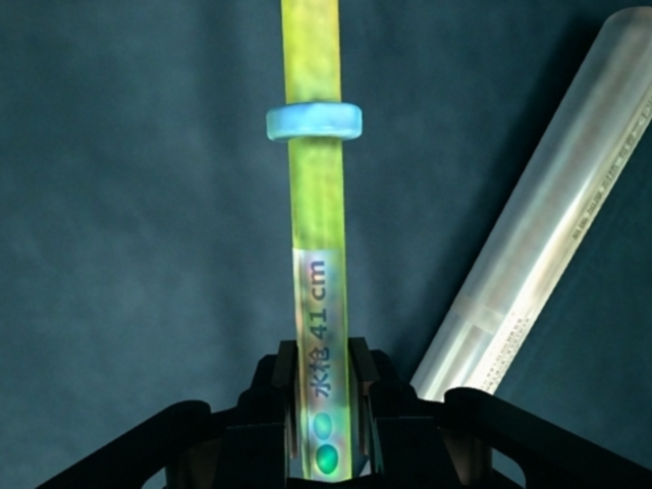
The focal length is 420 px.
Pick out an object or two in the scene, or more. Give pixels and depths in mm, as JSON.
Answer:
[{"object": "shiny silvery roll", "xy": [474, 335], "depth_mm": 205}]

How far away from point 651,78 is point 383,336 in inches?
6.89

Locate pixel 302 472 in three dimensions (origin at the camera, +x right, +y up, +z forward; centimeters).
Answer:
(-1.4, -13.5, 25.0)

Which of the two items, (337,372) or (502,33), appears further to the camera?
(502,33)

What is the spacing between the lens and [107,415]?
9.43 inches

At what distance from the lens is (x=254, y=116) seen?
21.8 cm

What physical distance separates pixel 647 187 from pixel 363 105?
162 millimetres

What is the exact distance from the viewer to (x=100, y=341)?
0.763 feet

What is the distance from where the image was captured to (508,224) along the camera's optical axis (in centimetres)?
20.6

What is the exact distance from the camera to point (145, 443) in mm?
89

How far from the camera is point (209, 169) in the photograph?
0.221 meters

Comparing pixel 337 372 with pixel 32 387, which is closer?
pixel 337 372

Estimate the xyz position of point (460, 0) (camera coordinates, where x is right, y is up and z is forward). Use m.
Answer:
(0.068, 0.123, 0.213)

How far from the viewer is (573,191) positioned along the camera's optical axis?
193 millimetres

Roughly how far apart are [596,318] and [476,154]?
0.119 metres

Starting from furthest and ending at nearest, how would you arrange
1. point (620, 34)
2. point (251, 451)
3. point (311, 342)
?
point (620, 34), point (311, 342), point (251, 451)

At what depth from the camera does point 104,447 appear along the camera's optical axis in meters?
0.088

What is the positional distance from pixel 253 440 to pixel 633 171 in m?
0.247
